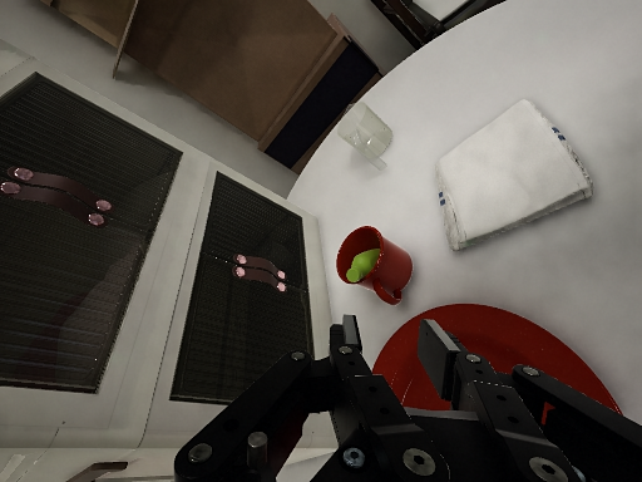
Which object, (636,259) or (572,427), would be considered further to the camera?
(636,259)

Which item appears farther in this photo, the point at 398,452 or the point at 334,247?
the point at 334,247

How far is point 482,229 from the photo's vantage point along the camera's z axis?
362 mm

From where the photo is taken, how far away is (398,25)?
1.151m

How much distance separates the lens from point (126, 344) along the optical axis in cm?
30.2

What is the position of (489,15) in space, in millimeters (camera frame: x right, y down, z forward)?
(299, -399, 532)

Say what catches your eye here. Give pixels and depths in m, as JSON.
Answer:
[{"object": "red mug", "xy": [390, 261], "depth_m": 0.409}, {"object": "white folded towel", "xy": [489, 200], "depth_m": 0.375}, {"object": "clear measuring cup", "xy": [366, 126], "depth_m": 0.568}]

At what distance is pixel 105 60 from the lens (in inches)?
38.84

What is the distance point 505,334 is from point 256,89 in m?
1.175

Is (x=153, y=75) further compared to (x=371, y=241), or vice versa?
(x=153, y=75)

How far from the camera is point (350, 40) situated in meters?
1.041

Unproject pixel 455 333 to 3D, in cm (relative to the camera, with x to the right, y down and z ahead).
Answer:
(15.6, 10.7, 34.7)

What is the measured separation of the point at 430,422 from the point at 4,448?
1.048ft

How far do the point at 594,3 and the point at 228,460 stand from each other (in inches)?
24.15

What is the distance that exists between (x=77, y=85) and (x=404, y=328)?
0.587 metres

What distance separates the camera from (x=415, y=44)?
48.71 inches

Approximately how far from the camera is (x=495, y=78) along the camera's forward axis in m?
0.468

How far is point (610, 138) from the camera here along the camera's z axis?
0.320m
